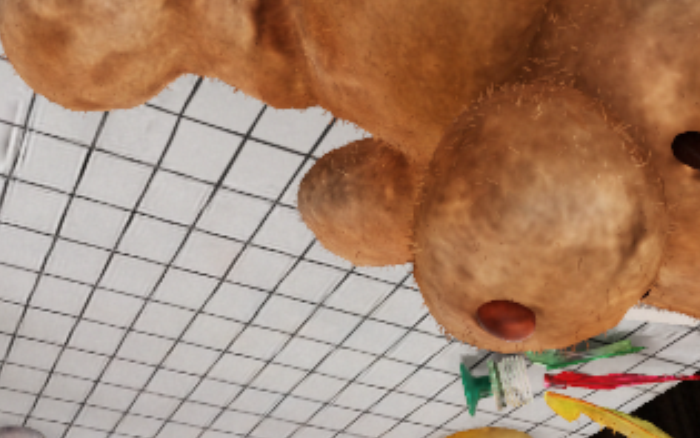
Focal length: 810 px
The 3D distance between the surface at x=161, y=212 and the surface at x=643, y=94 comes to 367 mm.
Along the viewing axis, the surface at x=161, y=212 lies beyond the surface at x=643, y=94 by 315 mm.
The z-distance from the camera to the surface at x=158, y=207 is 501 mm.
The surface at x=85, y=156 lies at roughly 461 mm from the camera.
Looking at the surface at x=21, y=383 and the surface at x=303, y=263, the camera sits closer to the surface at x=303, y=263.
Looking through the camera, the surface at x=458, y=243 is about 189 mm away.
